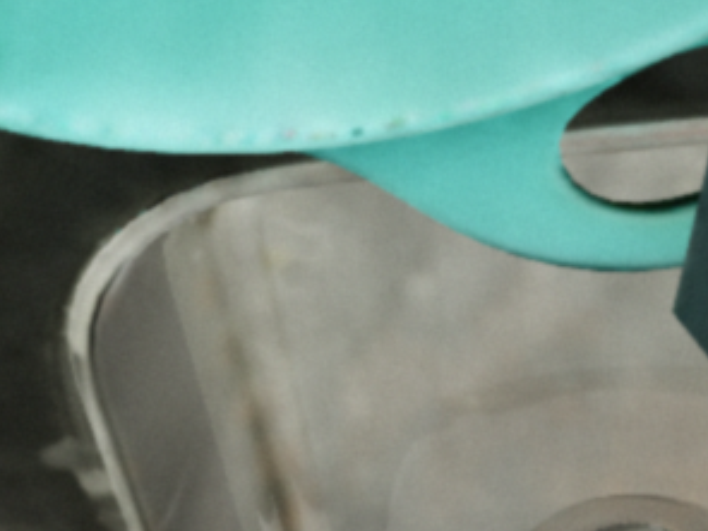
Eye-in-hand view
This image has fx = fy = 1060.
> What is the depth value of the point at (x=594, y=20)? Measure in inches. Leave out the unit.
4.9
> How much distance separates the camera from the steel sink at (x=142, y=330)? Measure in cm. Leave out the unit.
34.7
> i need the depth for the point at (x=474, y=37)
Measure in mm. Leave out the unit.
132
